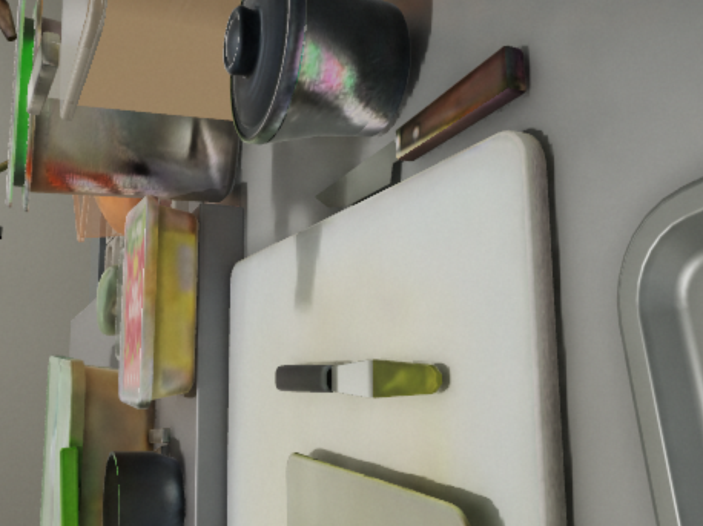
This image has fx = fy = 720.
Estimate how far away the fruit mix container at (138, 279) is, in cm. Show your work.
Physical size ≈ 17.4 cm
Edges: (134, 407), (142, 199)
Size in the image = √((142 - 134)² + (407 - 199)²) = 208 px
Depth = focal length × physical size / size in the image = 720 × 17.4 / 208 = 60.2 cm
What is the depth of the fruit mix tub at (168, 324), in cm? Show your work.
Physical size ≈ 15.4 cm
Edges: (172, 395), (179, 210)
Size in the image = √((179 - 172)² + (395 - 210)²) = 185 px
Depth = focal length × physical size / size in the image = 720 × 15.4 / 185 = 59.9 cm
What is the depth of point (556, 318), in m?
0.279
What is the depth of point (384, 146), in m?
0.413
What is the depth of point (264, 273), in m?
0.544
